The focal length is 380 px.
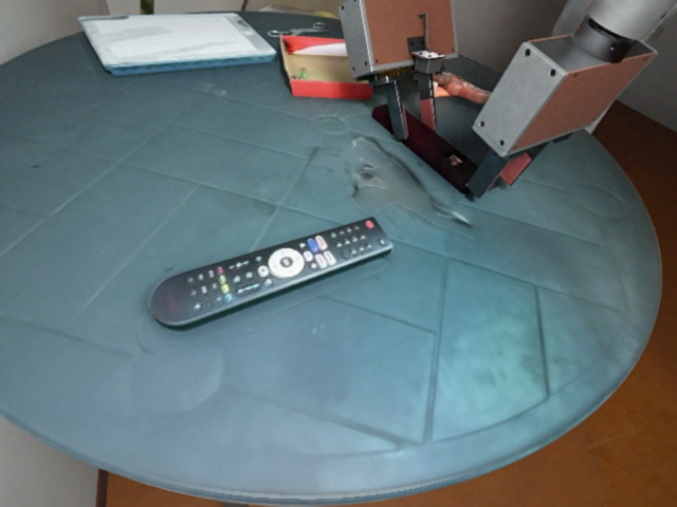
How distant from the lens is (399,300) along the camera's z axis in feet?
1.158

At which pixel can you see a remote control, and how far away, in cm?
(189,312), 29.3 cm

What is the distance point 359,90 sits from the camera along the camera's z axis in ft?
1.930

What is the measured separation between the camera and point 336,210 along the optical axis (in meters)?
0.423

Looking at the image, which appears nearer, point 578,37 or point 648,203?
point 578,37

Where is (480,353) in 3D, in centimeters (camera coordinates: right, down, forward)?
(12.2, 8.6, 32.7)

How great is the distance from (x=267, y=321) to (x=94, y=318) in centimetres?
13.5

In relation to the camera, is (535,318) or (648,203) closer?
(535,318)

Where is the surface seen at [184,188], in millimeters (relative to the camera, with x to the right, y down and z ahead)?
(-167, -71, 415)

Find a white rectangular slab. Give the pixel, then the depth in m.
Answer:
(184, 36), 0.629 m

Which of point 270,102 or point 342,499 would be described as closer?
point 342,499

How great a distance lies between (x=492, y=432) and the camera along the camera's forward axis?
284mm

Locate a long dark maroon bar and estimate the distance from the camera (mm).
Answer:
(417,142), 508 mm

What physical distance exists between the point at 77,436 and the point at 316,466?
156 mm

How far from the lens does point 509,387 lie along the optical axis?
310mm

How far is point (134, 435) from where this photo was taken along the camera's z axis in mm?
252

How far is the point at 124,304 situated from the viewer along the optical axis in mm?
313

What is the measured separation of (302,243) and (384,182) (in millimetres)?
166

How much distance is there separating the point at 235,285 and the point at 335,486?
0.165m

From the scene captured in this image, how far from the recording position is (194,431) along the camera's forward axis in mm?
258
